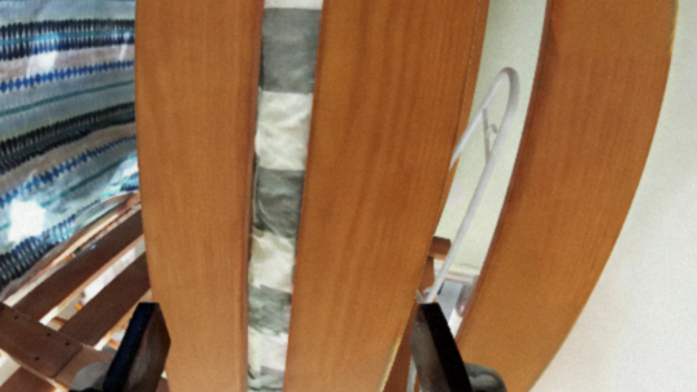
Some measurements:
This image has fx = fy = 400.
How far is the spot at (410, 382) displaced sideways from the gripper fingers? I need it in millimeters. I need to move sideways to line up with the spot at (410, 382), and the move is 115 mm to the right.
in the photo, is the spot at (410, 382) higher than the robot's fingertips No.
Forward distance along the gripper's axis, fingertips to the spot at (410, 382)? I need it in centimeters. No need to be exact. In the pointing direction, the distance still to close between the jaws and the spot at (410, 382) is 12 cm.
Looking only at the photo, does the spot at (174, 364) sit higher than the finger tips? No.
